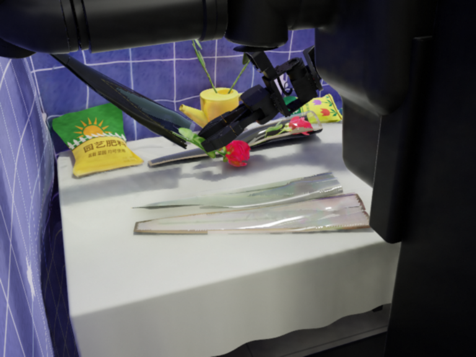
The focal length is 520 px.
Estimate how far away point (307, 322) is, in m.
0.96
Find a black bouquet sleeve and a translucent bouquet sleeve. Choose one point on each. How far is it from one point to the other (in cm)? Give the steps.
Black bouquet sleeve: at (141, 107), depth ~ 107.3 cm
Translucent bouquet sleeve: at (266, 193), depth ~ 107.8 cm
Gap in the image plane ~ 31.1 cm
Depth gap = 107.8 - 107.3 = 0.5 cm
Distance = sqrt(gap in the image plane**2 + depth gap**2) = sqrt(31.1**2 + 0.5**2) = 31.1 cm
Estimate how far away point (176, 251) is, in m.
0.93
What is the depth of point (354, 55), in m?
0.66
